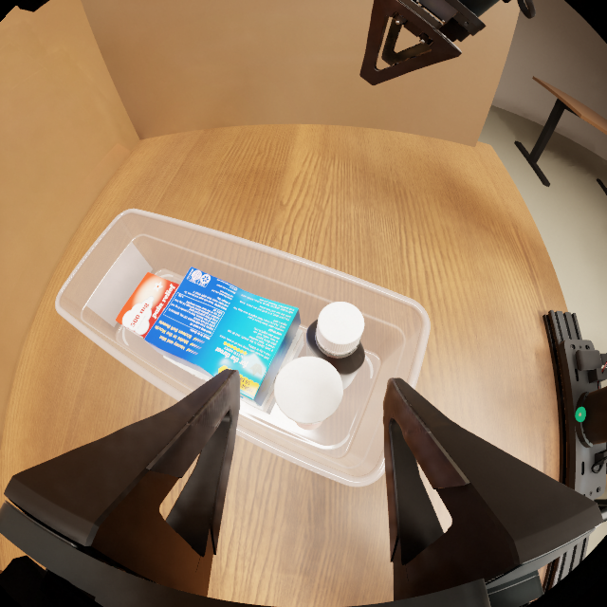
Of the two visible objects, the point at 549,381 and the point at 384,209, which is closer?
the point at 549,381

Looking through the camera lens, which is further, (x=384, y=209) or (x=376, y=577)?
(x=384, y=209)

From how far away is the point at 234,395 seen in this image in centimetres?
9.2

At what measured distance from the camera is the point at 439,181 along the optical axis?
0.411m

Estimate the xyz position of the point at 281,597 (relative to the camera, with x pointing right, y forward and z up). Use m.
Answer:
(-0.021, 0.163, -0.274)

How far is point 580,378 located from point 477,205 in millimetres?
306

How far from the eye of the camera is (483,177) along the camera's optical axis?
1.396 feet

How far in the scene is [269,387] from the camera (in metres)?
0.223

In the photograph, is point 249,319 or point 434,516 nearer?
point 434,516

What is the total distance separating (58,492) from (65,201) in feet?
1.753

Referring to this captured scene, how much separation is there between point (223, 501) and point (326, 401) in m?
0.066

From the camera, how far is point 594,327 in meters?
1.036

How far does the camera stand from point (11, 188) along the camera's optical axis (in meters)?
0.233

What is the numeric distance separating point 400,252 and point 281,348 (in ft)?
0.685

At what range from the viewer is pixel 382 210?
0.375m

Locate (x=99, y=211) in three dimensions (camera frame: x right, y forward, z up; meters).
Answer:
(-0.368, 0.403, 0.166)

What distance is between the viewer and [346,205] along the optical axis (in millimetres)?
379
